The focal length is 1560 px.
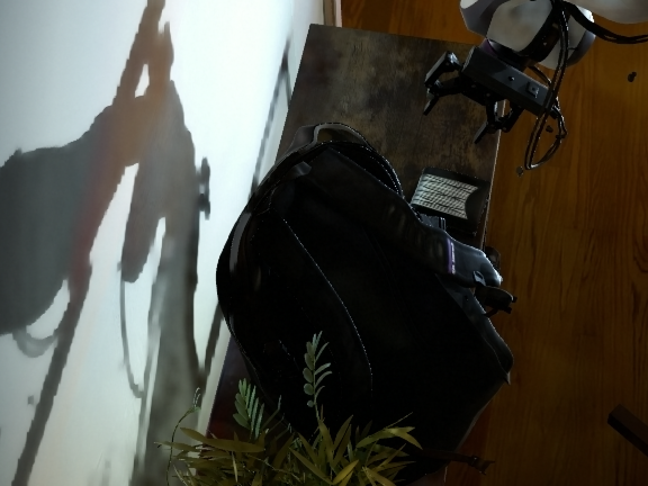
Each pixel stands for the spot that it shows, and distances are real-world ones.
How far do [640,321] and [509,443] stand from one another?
15.69 inches

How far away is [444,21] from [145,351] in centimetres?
194.3

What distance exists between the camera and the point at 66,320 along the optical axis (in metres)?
1.574

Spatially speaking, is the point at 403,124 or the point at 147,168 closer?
the point at 147,168

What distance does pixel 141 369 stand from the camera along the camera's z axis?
1916 mm

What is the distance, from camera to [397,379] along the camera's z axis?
7.015 ft

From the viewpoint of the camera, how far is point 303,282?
203.4cm

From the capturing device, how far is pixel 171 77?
6.179 feet

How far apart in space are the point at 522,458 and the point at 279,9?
1055 mm

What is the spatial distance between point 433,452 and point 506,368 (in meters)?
0.173

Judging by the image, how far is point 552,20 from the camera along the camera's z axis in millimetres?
2047

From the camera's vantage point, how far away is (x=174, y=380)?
2118 mm

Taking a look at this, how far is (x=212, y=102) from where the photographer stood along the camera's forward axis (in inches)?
83.93

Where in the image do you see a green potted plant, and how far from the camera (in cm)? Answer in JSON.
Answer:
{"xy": [360, 473], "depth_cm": 180.8}

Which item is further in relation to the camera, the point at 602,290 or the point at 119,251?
the point at 602,290

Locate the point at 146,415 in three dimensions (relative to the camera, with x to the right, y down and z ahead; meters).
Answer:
(-0.223, 0.218, 1.977)

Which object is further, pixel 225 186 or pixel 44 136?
pixel 225 186

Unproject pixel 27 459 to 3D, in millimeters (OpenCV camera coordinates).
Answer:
(-283, 207, 1501)
